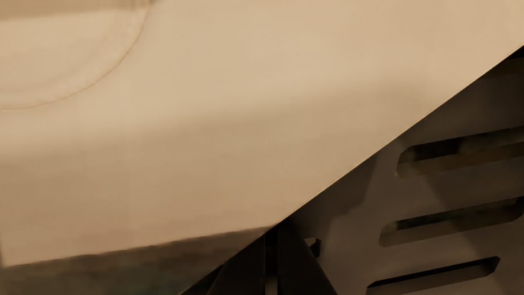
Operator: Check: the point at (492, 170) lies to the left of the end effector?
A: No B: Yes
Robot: A: No
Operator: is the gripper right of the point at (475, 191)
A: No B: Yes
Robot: A: No
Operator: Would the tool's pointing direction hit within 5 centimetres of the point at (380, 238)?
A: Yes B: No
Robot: A: Yes
